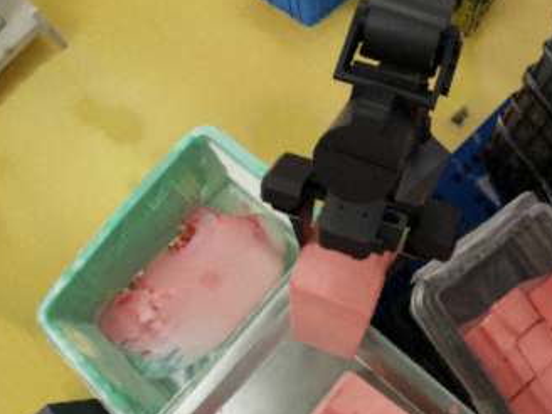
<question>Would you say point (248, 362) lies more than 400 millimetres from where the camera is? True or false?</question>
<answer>True.</answer>
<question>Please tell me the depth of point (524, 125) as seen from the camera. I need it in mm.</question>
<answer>About 1109 millimetres.</answer>
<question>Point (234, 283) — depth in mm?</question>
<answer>About 993 millimetres.</answer>
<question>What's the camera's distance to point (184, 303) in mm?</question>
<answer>About 997 millimetres.</answer>
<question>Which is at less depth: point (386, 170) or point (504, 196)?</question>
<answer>Point (386, 170).</answer>
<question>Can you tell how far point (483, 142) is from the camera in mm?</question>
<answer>About 1464 millimetres.</answer>
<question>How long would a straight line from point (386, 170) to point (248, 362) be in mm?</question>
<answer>About 492 millimetres.</answer>
